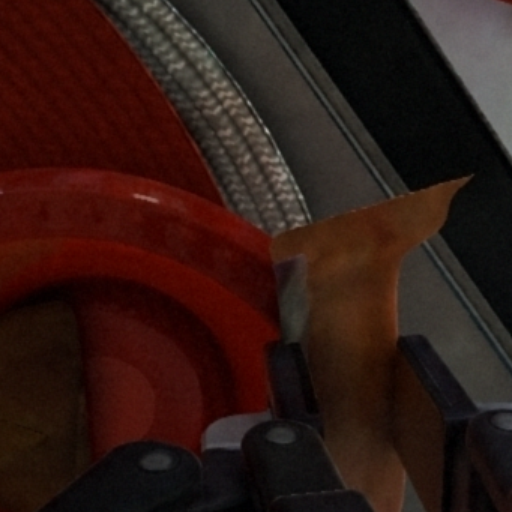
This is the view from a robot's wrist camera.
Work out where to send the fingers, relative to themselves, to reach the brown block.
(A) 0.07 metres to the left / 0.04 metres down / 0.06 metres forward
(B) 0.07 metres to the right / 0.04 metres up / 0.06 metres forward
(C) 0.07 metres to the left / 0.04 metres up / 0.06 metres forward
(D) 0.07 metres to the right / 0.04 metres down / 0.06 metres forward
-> (A)
